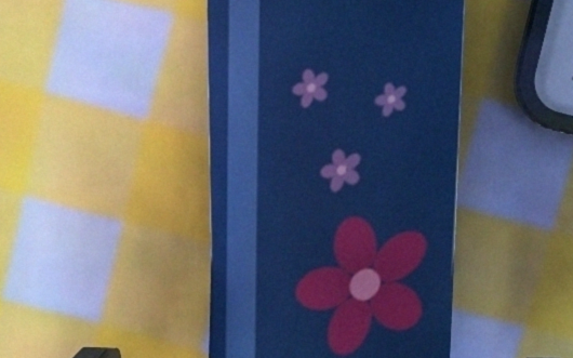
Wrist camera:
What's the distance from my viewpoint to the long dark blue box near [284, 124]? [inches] 5.2 inches.
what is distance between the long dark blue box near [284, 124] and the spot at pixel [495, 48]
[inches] 2.6 inches.
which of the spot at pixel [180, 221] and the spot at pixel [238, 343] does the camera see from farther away The spot at pixel [180, 221].
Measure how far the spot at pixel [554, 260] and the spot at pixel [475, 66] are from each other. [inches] 2.2 inches.
